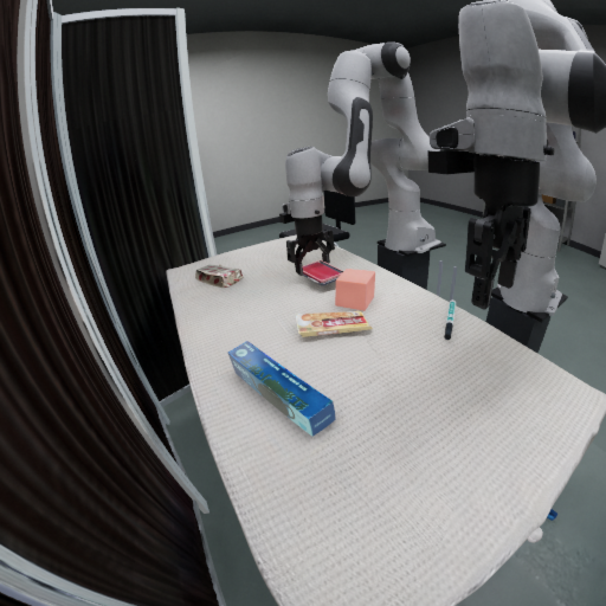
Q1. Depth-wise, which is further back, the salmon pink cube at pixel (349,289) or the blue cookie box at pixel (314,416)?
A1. The salmon pink cube is farther.

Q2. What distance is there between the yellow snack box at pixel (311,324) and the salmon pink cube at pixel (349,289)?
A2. Estimated: 13.0 cm.

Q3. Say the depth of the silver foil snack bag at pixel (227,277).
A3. Looks like 86.7 cm.

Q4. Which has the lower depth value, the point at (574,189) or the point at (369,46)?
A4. The point at (574,189) is in front.

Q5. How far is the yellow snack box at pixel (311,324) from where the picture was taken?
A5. I'd say 61.7 cm.

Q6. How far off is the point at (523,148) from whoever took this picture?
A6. Roughly 20.0 cm.

